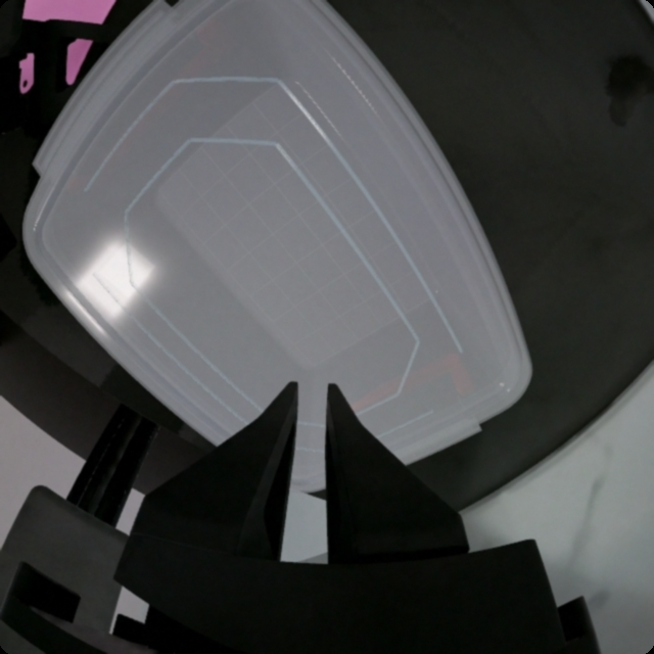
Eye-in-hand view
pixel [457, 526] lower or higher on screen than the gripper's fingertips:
Lower.
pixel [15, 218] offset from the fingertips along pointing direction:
9.6cm.
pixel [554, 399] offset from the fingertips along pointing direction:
9.8cm.
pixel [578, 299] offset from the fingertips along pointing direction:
9.5cm.
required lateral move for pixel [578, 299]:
Right.
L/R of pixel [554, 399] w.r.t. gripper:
Right.
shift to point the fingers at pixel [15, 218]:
26.2cm to the left, then 8.0cm up.
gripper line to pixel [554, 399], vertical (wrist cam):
10.9cm down.
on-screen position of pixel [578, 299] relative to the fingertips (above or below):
Above.
